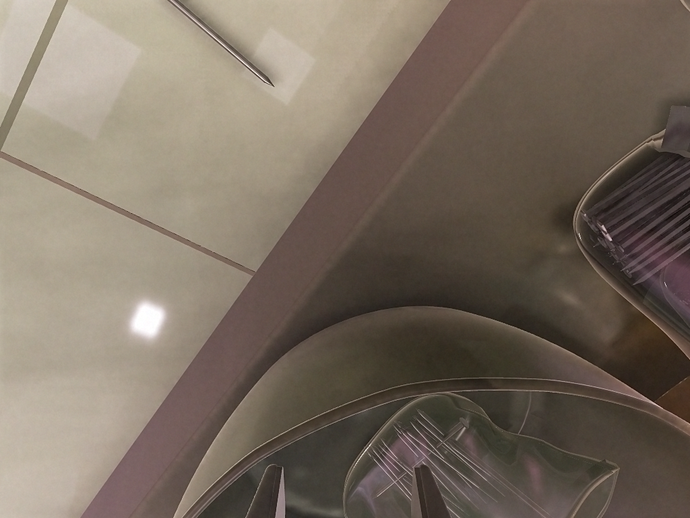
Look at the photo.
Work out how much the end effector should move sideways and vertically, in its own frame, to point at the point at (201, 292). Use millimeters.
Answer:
Move 85 millimetres left and 59 millimetres down.
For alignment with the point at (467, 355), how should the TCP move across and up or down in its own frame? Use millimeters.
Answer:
It's 42 millimetres right and 21 millimetres down.
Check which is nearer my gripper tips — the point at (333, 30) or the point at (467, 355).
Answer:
Closer one's the point at (467, 355).
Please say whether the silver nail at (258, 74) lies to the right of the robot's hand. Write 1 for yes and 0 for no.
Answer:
0
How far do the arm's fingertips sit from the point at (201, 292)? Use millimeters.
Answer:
About 232 millimetres straight-line.
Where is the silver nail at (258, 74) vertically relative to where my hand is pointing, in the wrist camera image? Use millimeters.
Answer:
64 millimetres up in the tool frame.
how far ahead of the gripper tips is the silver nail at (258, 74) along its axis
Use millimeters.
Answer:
Around 190 millimetres to go.
